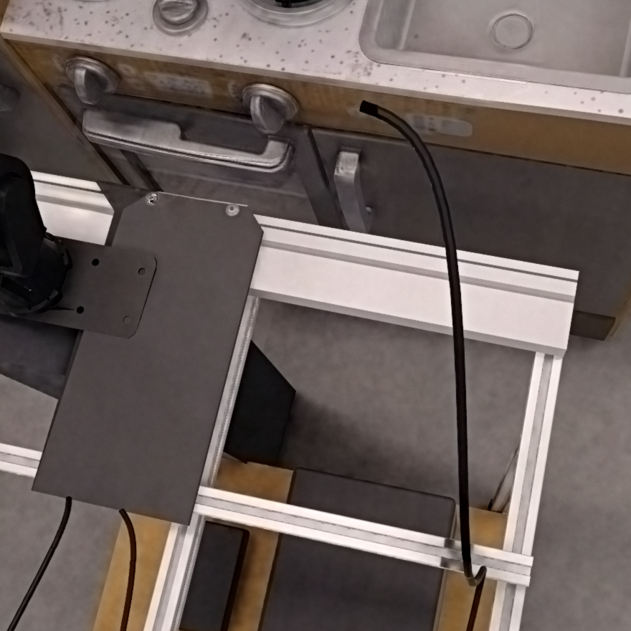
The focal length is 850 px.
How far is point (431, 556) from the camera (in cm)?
58.1
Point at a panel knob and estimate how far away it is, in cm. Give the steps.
Pixel: (272, 116)
Opposite edges: (253, 120), (280, 94)
Size in pixels = √((280 − 253)² + (120 − 94)²) = 37 px
Real size ≈ 3.6 cm
Distance = focal length × real size / size in pixels = 850 × 3.6 / 37 = 82.7 cm
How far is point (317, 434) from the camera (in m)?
1.32
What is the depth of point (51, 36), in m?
0.82
